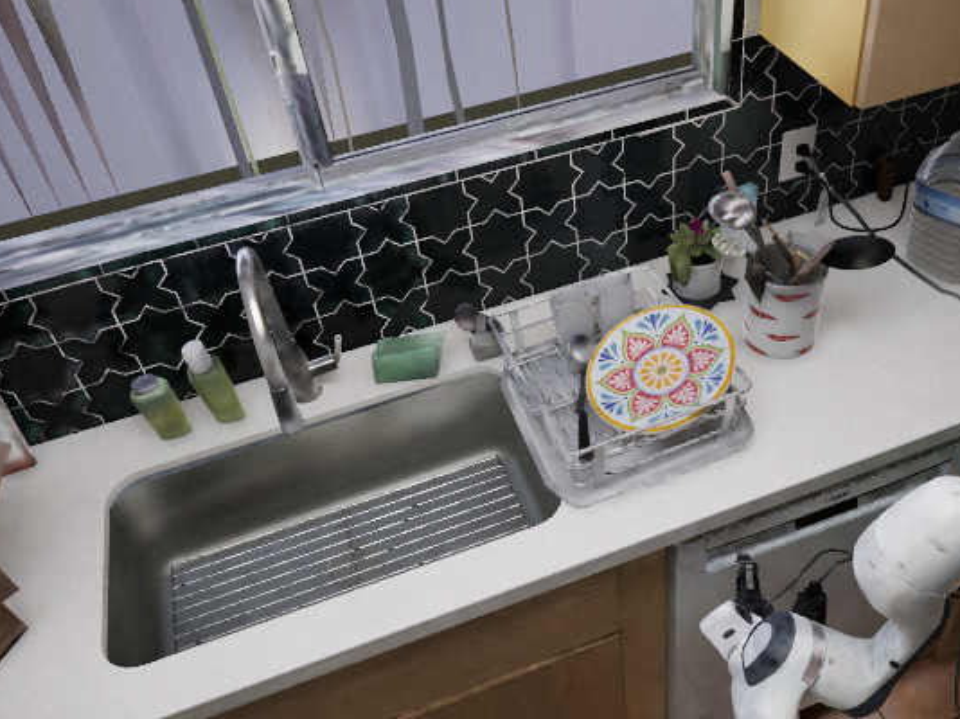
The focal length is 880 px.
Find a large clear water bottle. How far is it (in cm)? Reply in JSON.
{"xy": [939, 229], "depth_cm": 169.1}
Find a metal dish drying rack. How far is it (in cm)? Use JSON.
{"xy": [601, 475], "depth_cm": 140.8}
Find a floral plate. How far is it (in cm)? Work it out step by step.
Location: (655, 378)
Opposite edges: (586, 389), (731, 334)
Apparent size = √((731 − 586)² + (389 − 334)²) = 155 px
Real size ≈ 26.1 cm
Depth = focal length × real size ÷ apparent size = 880 × 26.1 ÷ 155 = 148.2 cm
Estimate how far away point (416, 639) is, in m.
1.304
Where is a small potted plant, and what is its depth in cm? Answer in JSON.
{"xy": [698, 254], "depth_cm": 168.6}
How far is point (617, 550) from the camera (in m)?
1.349
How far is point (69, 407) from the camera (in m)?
1.614
